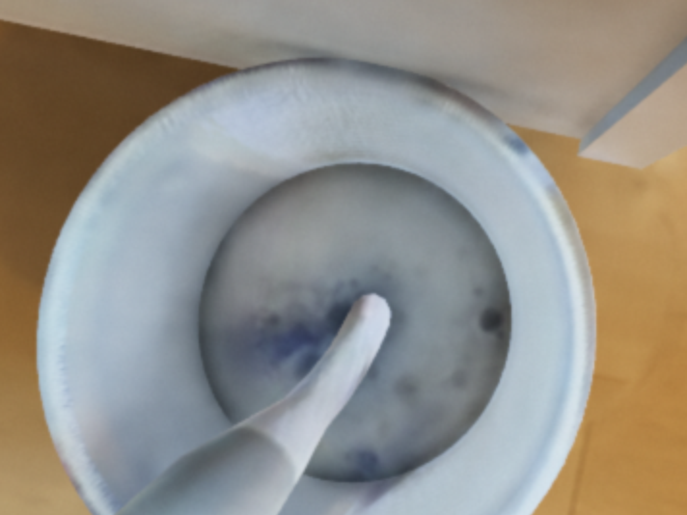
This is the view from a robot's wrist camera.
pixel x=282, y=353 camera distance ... 24.9 centimeters
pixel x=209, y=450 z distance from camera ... 16.5 centimeters
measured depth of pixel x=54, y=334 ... 17.4 centimeters
